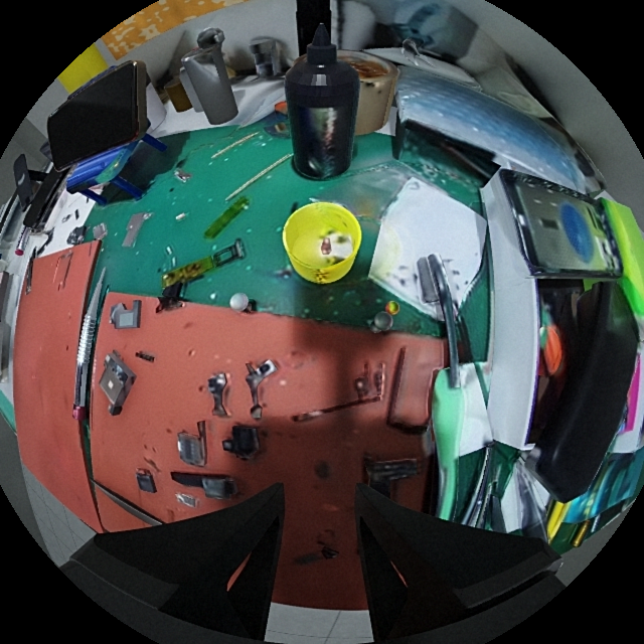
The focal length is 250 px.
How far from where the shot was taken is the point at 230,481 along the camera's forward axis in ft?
0.383

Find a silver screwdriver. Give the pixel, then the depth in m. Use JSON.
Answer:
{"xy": [79, 379], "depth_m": 0.125}

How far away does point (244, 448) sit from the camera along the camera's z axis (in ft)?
0.394

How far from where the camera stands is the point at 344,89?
3.39 inches

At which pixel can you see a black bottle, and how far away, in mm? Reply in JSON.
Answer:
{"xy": [317, 104], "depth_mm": 94}

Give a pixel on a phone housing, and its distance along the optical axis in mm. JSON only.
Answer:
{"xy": [537, 223], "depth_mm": 103}

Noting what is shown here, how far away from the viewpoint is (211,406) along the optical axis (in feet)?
0.419

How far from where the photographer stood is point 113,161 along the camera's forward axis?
0.109 metres

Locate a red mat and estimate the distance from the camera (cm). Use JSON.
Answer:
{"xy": [158, 393], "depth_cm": 12.8}

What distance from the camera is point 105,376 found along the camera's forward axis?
0.121 meters

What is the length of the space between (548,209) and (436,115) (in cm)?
9.9

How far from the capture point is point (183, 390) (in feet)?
0.423

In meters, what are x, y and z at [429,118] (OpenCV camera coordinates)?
(0.069, -0.131, 0.111)

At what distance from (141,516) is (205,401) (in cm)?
11.8

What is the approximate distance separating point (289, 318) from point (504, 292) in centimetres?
13.8

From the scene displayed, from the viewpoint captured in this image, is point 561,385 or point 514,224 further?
point 561,385

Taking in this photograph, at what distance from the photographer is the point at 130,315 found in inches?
5.20

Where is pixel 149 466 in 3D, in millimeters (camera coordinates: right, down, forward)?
(-117, 98, 120)

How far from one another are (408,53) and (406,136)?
0.452 ft

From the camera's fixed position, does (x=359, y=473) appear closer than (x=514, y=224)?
No
